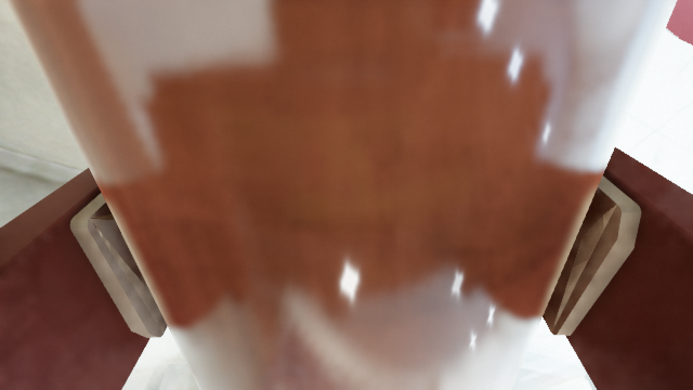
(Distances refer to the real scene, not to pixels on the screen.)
Now find how far the point at 421,21 is from the point at 543,132. Roughly is fine. Answer: roughly 0.01 meters
What distance is the point at 129,72 from the camera at? Roughly is fine. Answer: roughly 0.02 meters
Quick one: depth of the point at 543,132? Roughly is fine. Answer: roughly 0.02 meters
please estimate depth for the point at 450,287
Roughly is fine. Answer: roughly 0.03 meters
How far is the point at 450,287 to the point at 129,72? Roughly is fine. Answer: roughly 0.03 meters
Along the viewing direction, how far away is the point at 41,31? Roughly is fine. Answer: roughly 0.02 meters
How far does the point at 664,306 lie from the point of view of this shot? Roughly is fine. Answer: roughly 0.03 meters
Does the point at 421,21 sit beyond the 0.04 meters mark from the camera? Yes or no? Answer: no
